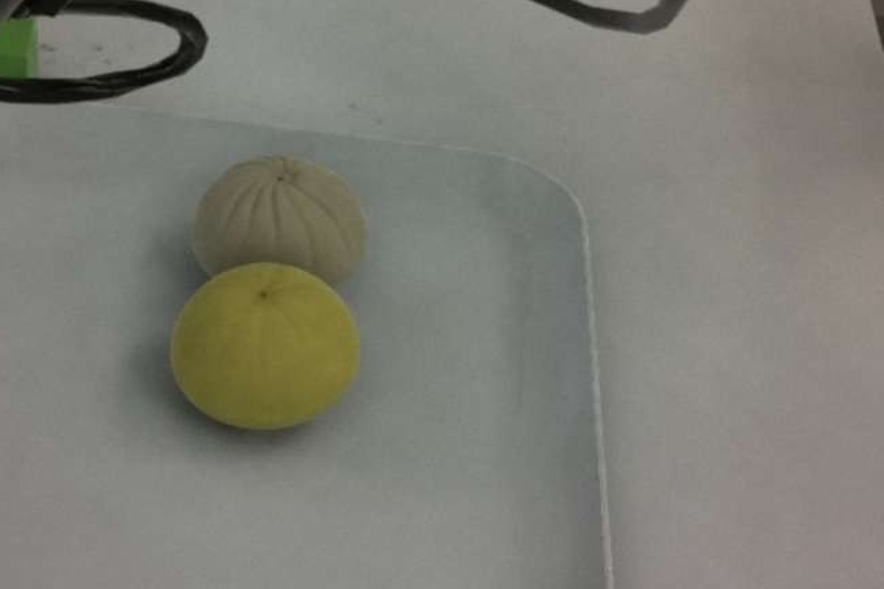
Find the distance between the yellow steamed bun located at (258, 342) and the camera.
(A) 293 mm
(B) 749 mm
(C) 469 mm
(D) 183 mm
(C)
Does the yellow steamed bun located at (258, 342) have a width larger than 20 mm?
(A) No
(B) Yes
(B)
